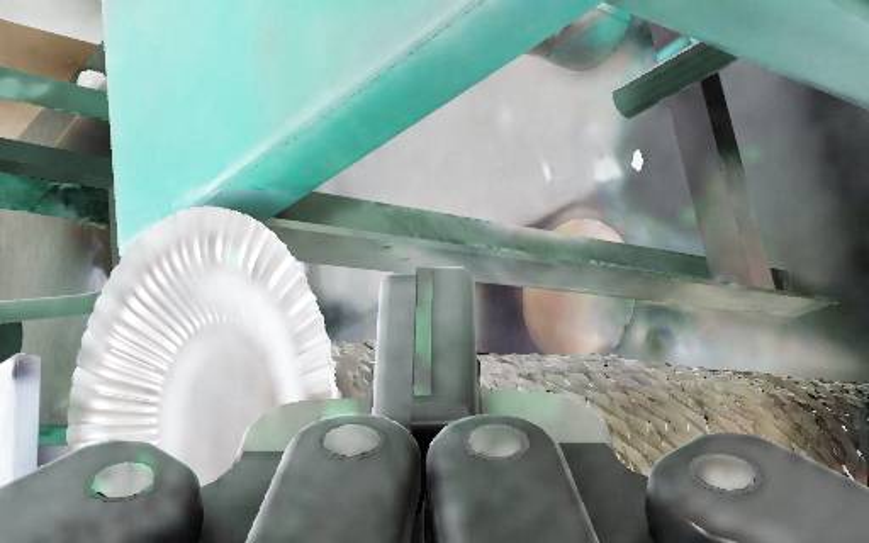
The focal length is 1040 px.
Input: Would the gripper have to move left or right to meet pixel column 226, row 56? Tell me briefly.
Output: I'd say left.
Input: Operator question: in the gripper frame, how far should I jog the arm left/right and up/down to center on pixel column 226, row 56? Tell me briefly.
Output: Move the gripper 10.4 centimetres left and 5.0 centimetres down.
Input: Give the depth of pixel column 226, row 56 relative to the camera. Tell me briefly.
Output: 52.5 centimetres, roughly.
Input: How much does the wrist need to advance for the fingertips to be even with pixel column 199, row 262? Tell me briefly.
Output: Looks like 36.5 centimetres.
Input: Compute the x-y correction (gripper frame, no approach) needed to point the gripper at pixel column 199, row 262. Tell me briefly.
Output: Go 11.8 centimetres left and 14.7 centimetres down.
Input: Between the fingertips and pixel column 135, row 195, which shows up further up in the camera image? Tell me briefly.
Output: In the camera image, pixel column 135, row 195 appears further up.
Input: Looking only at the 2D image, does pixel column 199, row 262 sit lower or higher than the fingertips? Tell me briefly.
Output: Pixel column 199, row 262 is higher in the 2D image.
